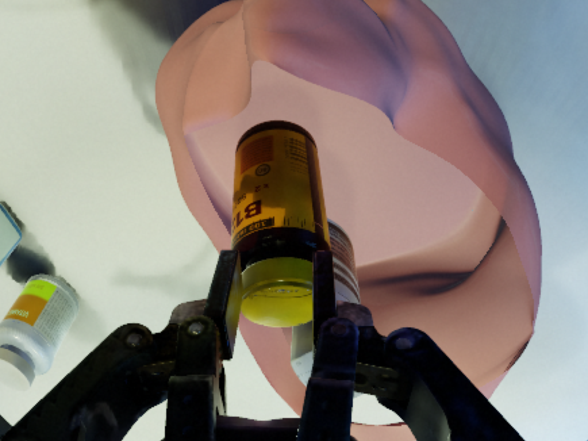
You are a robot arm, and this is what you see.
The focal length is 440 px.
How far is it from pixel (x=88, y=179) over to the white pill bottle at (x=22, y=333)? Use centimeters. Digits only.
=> 12.9
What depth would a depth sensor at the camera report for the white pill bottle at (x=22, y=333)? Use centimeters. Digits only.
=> 28.3
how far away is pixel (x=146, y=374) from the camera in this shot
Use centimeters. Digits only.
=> 12.3
